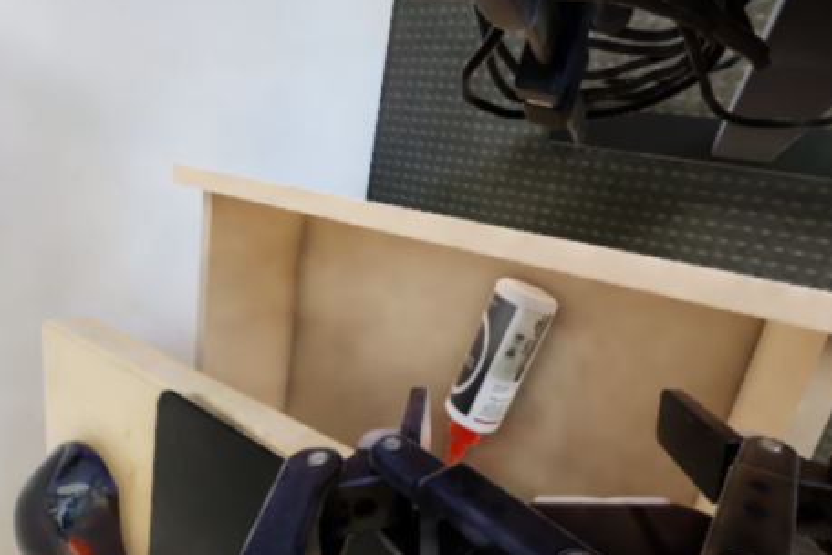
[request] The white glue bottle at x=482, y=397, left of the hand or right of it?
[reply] Left.
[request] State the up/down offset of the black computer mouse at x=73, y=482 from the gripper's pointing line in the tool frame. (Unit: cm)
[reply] Down 8.9 centimetres.
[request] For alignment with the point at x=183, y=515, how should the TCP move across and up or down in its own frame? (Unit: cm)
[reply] Left 18.4 centimetres; down 9.1 centimetres.
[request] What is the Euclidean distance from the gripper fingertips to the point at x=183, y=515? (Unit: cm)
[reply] Approximately 20.8 centimetres.
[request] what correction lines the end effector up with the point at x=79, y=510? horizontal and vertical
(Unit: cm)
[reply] Left 26.3 centimetres; down 10.4 centimetres.
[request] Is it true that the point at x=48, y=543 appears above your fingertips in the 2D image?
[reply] No.
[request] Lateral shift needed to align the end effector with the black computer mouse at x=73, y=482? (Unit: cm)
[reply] Left 26.8 centimetres.
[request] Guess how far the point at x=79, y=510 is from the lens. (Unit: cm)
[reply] Approximately 25.4 centimetres.
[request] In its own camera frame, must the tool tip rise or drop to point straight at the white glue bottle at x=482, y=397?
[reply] Down.
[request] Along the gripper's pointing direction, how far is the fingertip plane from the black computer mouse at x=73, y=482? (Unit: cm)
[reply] Approximately 6.3 centimetres.
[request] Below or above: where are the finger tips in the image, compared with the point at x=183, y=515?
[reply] Above.
